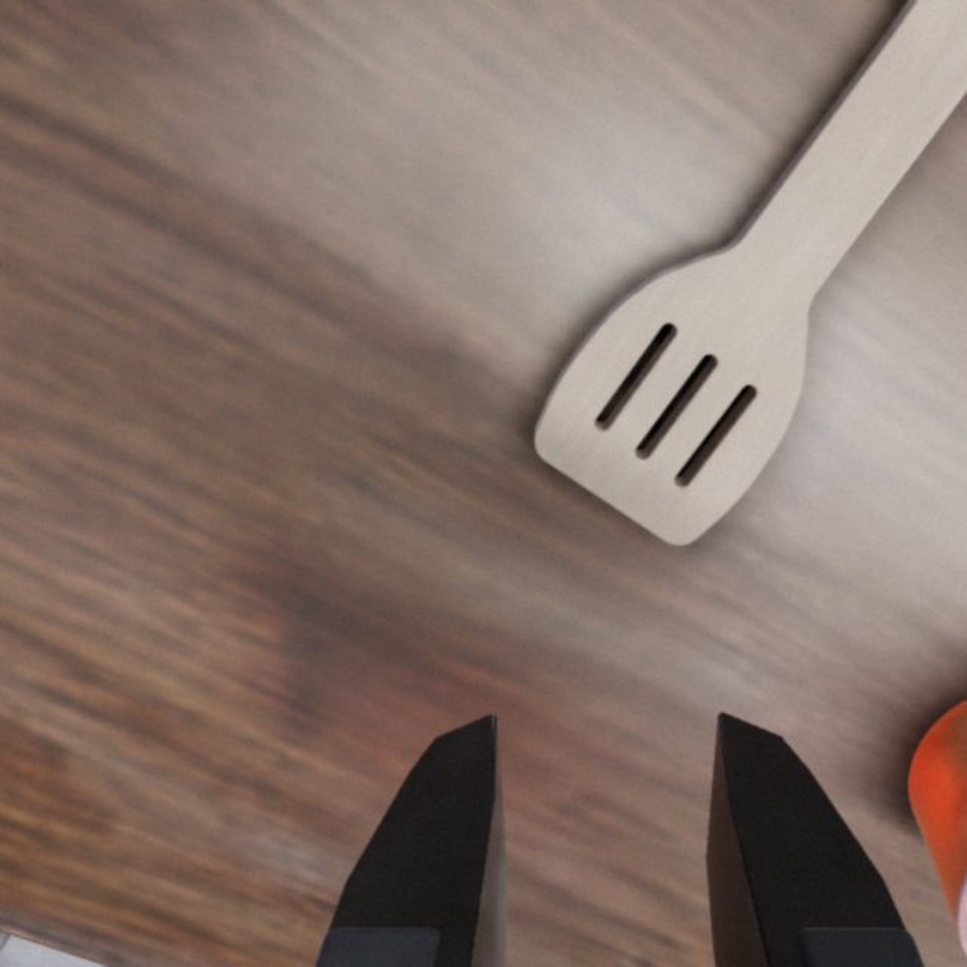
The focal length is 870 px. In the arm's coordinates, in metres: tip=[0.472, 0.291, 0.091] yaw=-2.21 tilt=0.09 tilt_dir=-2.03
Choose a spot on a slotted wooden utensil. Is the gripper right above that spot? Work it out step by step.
Slotted wooden utensil: pixel (824, 218)
Spot straight below the gripper: (575, 555)
Error right in the picture ≈ 0.045 m
Error up in the picture ≈ 0.070 m
Picture right, in the arm's axes = (cos(yaw), sin(yaw)) = (cos(-2.21), sin(-2.21)) = (-0.597, -0.803)
Picture up, in the arm's axes = (-sin(yaw), cos(yaw)) = (0.803, -0.597)
Move = error right × picture right + error up × picture up = 0.045 × (-0.597, -0.803) + 0.070 × (0.803, -0.597) = (0.029, -0.078) m
Goal = tip + move = (0.472, 0.291) + (0.029, -0.078) = (0.501, 0.213) m
Distance to move = √(0.029² + (-0.078)²) = 0.083 m
Lined up (within 0.02 m)? 0.083 ≥ 0.02, so no
